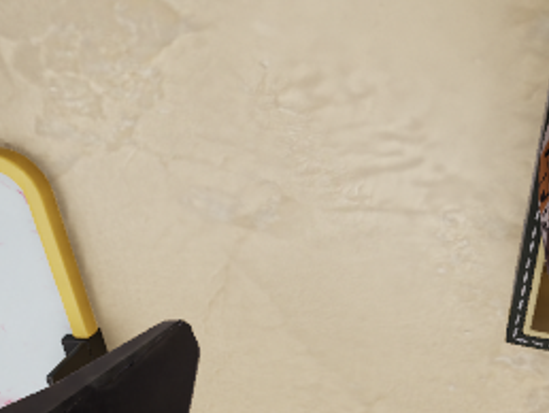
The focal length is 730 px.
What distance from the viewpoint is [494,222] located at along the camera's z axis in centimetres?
28.1

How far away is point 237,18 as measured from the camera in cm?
28.5

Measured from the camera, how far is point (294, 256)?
0.322m

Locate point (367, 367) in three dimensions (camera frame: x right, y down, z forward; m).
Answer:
(0.044, 0.075, 0.335)

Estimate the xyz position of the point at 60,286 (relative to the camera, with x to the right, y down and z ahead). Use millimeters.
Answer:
(-97, 38, 365)

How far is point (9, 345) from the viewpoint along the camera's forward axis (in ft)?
1.311

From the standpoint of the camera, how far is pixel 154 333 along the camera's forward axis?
0.467 ft

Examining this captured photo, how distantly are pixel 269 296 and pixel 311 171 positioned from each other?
0.068m

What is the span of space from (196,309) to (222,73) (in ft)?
0.386

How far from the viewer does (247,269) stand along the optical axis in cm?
33.4

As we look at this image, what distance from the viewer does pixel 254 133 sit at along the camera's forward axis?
30.3 centimetres

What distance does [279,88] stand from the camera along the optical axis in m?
0.291

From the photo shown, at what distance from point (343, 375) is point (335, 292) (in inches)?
1.81

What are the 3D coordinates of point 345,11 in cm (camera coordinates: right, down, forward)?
(2.7, -7.1, 26.8)

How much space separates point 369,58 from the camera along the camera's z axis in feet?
0.893
